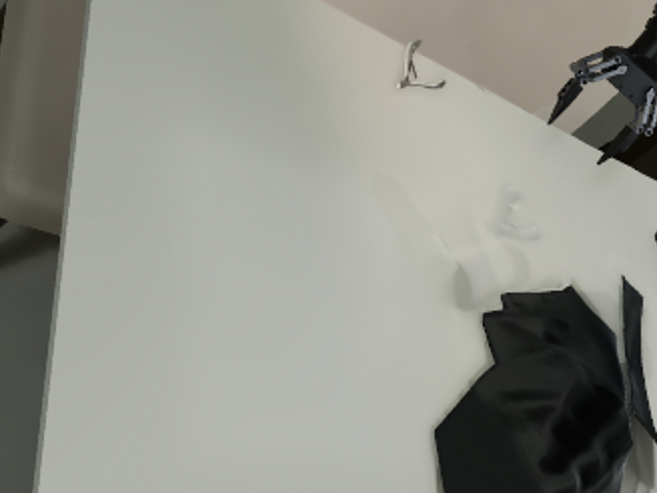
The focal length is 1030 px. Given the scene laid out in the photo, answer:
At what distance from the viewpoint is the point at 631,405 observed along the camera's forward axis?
4.493 ft

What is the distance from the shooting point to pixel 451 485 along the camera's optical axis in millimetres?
1116

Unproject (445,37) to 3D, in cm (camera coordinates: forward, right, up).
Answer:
(163.6, 18.6, 32.4)

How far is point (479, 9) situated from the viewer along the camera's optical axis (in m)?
1.600

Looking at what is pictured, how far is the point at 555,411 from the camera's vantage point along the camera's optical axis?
1.232 metres

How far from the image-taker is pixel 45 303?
179.0cm

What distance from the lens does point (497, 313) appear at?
4.181 feet

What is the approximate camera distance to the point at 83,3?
145.9 cm

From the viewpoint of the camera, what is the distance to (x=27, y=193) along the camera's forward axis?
130.8 centimetres

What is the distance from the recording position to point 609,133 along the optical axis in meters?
3.084

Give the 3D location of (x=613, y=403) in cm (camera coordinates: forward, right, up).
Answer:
(129.6, 37.1, -20.3)

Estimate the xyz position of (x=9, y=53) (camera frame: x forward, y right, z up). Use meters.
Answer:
(1.398, -0.393, 0.238)
